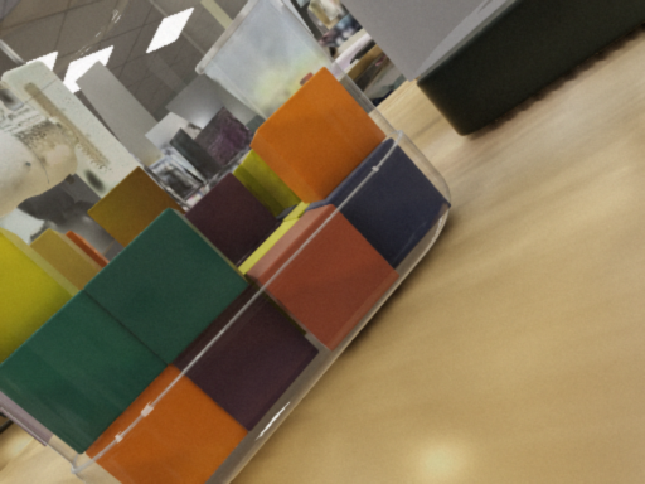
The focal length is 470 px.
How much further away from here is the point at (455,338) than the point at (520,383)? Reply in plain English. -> Along the depth axis, the point at (455,338) lies beyond the point at (520,383) by 0.8 inches.
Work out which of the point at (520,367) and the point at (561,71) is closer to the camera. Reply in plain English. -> Depth-wise, of the point at (520,367) and the point at (561,71), the nearer is the point at (520,367).
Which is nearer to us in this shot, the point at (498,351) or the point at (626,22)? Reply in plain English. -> Measured from the camera, the closer of the point at (498,351) and the point at (626,22) is the point at (498,351).
